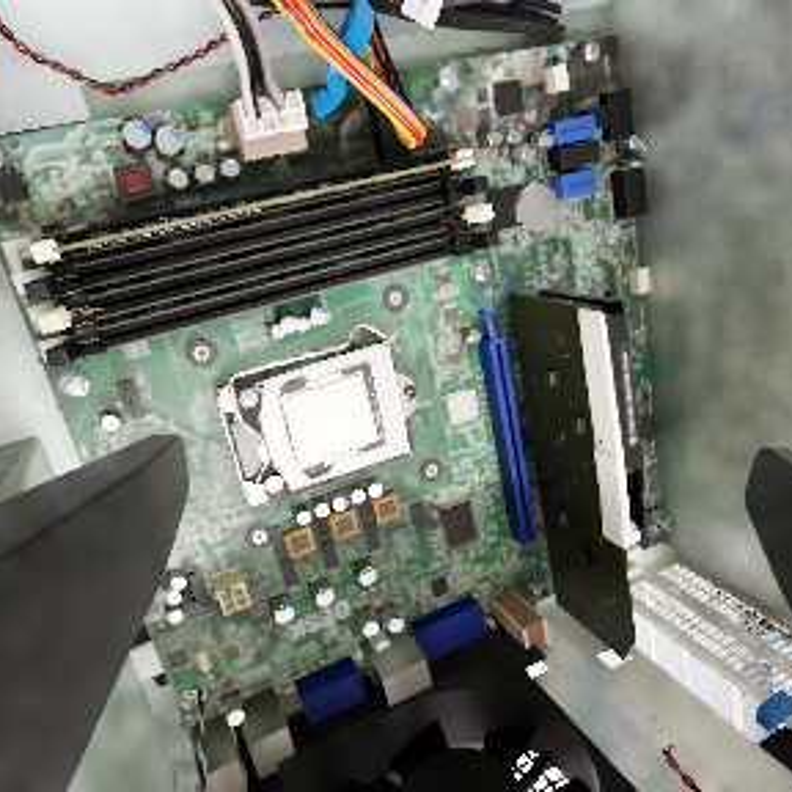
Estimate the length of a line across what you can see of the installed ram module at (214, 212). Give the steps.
Actual size ≈ 13.1 cm
Opposite edges: (52, 249), (469, 156)
Size in the image = √((469 - 52)² + (249 - 156)²) = 427 px
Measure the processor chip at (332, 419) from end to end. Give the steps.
Actual size ≈ 3.7 cm
Opposite edges: (289, 431), (379, 407)
Size in the image = √((379 - 289)² + (431 - 407)²) = 93 px
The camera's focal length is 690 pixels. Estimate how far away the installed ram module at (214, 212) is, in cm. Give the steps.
Distance = focal length · actual size / size in the image = 690 · 13.1 / 427 = 21.2 cm
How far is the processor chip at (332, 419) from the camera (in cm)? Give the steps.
Distance = focal length · actual size / size in the image = 690 · 3.7 / 93 = 27.5 cm
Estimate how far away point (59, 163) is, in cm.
21.3
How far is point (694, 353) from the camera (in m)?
0.297
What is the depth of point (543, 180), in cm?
28.1
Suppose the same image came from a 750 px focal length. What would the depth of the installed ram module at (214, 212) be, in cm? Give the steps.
Distance = focal length · actual size / size in the image = 750 · 13.1 / 427 = 23.0 cm
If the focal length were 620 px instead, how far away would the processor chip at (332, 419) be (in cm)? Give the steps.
Distance = focal length · actual size / size in the image = 620 · 3.7 / 93 = 24.7 cm
